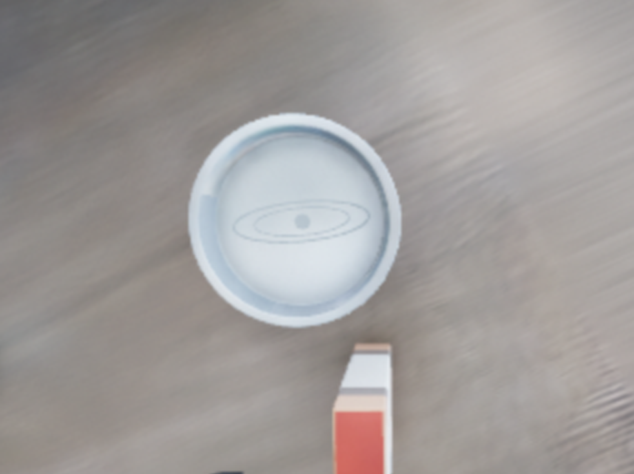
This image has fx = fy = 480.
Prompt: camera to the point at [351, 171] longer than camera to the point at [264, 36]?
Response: No.

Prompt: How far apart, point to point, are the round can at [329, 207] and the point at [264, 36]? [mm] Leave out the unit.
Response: 97

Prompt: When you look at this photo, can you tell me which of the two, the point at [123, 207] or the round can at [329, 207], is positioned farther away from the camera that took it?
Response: point at [123, 207]

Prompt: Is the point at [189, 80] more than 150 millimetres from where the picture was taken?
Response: Yes.

